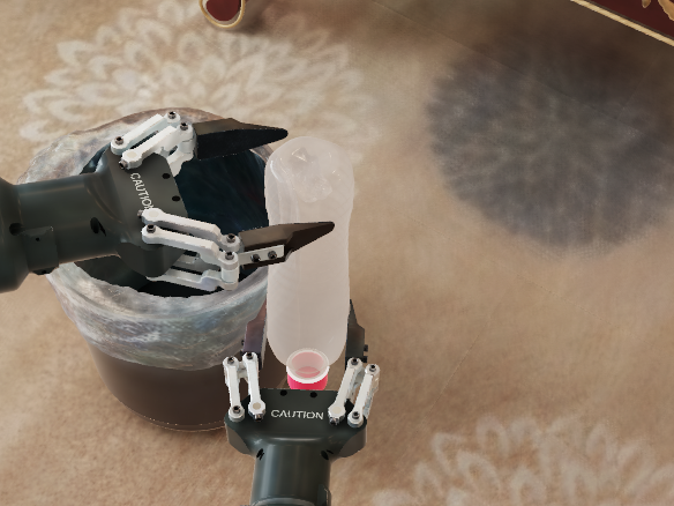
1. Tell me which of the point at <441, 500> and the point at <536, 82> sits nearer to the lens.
point at <441, 500>
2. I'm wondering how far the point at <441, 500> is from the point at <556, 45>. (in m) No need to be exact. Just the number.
0.7
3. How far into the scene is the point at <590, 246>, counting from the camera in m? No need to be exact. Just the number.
1.3
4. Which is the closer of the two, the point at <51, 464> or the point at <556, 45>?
point at <51, 464>
